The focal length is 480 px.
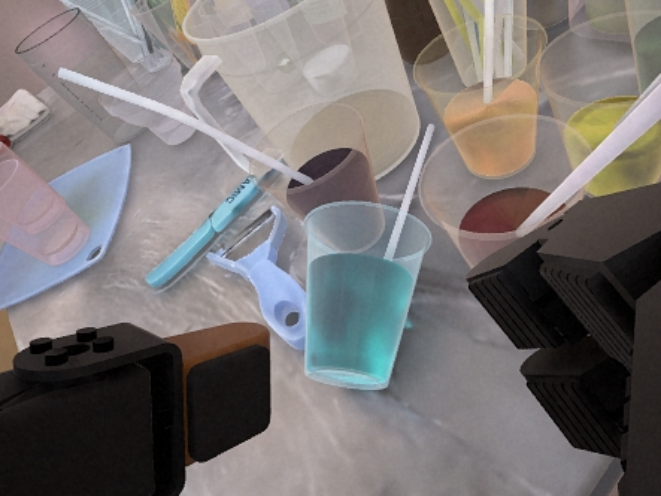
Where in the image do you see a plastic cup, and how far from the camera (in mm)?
[349, 251], 242 mm

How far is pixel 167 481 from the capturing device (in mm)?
110

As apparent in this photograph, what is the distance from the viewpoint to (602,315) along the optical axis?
0.227ft

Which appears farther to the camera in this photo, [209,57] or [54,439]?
[209,57]

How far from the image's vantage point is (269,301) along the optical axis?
30.9 centimetres

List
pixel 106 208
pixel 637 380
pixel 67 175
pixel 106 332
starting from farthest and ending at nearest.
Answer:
pixel 67 175, pixel 106 208, pixel 106 332, pixel 637 380

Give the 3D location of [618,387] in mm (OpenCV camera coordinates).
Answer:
(64, 31, 105)

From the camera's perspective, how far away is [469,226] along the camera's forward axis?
0.790 ft

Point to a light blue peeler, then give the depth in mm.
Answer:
(284, 292), 308 mm

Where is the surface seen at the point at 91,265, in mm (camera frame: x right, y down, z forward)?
(-218, 15, 449)

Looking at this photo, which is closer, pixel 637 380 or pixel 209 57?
pixel 637 380

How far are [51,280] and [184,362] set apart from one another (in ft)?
1.37

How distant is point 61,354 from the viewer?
0.09m

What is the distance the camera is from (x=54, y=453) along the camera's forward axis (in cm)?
8.7

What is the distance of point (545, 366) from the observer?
122 mm

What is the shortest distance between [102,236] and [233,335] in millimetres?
398

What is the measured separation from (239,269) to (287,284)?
0.05 metres

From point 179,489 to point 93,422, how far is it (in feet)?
0.09

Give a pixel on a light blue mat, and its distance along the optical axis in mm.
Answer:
(88, 184), 550 mm

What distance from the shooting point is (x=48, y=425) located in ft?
0.28
